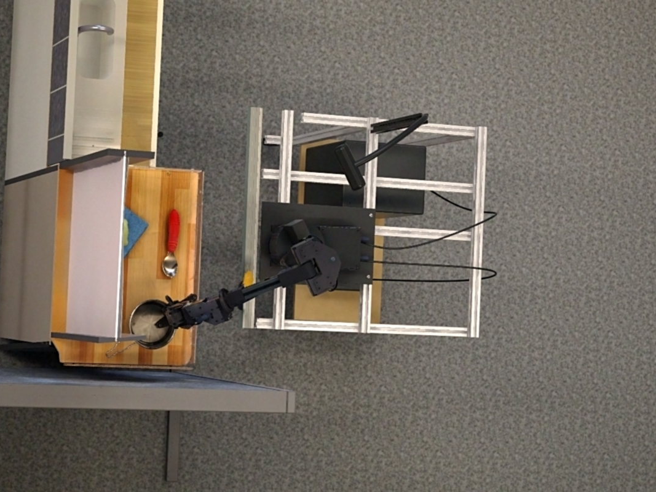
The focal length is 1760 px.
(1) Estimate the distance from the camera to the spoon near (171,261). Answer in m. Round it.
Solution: In camera coordinates, the spoon near (171,261) has a depth of 3.6 m.
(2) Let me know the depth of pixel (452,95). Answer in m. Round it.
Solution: From the lens, pixel (452,95) is about 4.5 m away.
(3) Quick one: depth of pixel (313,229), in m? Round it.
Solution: Along the camera's viewing axis, pixel (313,229) is 3.6 m out.
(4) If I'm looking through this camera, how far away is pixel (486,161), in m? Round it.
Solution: Pixel (486,161) is at a depth of 4.5 m.
